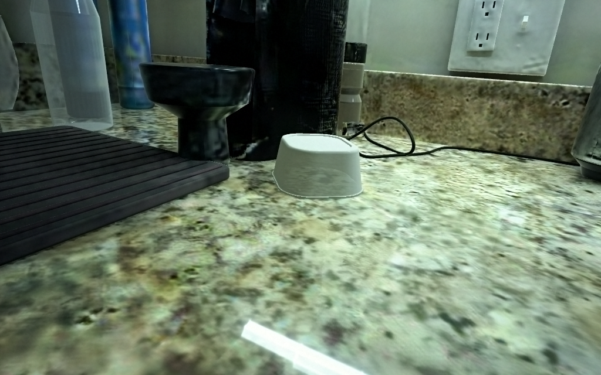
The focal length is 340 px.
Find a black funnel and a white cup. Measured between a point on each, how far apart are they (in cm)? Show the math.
Black funnel: at (203, 91), depth ≈ 29.4 cm
White cup: at (307, 168), depth ≈ 29.0 cm
Difference across the image ≈ 11.1 cm
Depth difference = 29.4 - 29.0 = 0.4 cm
Straight-line distance = √(difference across the image² + depth difference²) = √(11.1² + 0.4²) = 11.1 cm
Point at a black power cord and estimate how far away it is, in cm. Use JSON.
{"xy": [348, 128], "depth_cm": 52.8}
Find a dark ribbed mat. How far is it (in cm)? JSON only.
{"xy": [66, 199], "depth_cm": 23.6}
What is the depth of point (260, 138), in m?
0.378
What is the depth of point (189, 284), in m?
0.176
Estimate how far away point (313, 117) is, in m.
0.417
